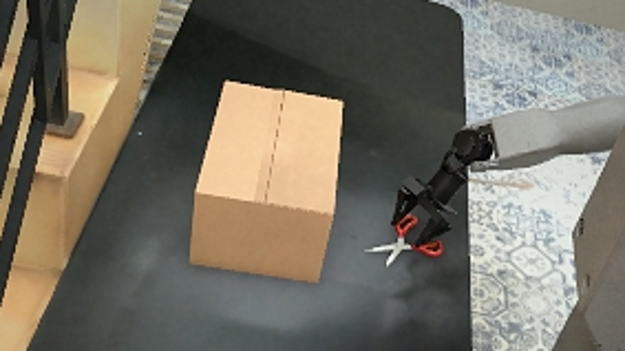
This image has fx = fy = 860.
The width of the brown cardboard box is about twenty-four centimetres.
